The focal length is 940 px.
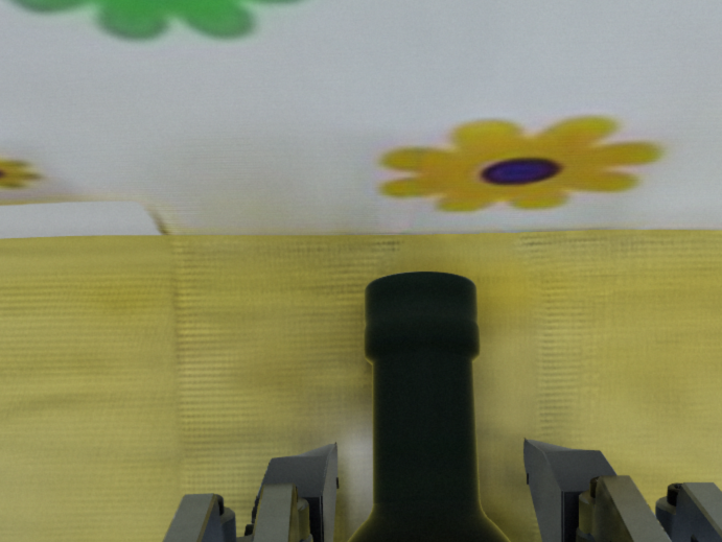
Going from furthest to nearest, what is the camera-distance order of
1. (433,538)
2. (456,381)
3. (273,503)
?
(456,381) > (433,538) > (273,503)

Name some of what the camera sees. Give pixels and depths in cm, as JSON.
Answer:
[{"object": "dark green oil bottle", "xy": [423, 317], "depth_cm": 24.6}]

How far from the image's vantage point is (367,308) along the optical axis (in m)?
0.258

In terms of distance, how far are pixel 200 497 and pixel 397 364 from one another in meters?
0.102

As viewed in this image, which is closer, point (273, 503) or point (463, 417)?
point (273, 503)

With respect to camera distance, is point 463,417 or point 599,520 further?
point 463,417

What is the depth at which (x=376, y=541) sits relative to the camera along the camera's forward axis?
0.229 m

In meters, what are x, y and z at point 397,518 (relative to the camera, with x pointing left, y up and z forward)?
(-0.009, -0.062, 0.232)

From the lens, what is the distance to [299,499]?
16.9 cm

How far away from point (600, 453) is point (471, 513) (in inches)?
2.05

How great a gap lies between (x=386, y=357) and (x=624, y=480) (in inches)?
4.12

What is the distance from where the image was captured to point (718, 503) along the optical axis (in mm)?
140

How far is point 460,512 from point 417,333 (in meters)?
0.047

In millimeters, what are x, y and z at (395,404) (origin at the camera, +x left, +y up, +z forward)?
(-9, -35, 244)

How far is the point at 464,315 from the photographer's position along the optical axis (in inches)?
9.87

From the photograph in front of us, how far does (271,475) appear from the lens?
187 mm

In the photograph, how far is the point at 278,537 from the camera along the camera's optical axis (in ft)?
0.436

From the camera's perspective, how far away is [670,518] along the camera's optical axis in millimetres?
157
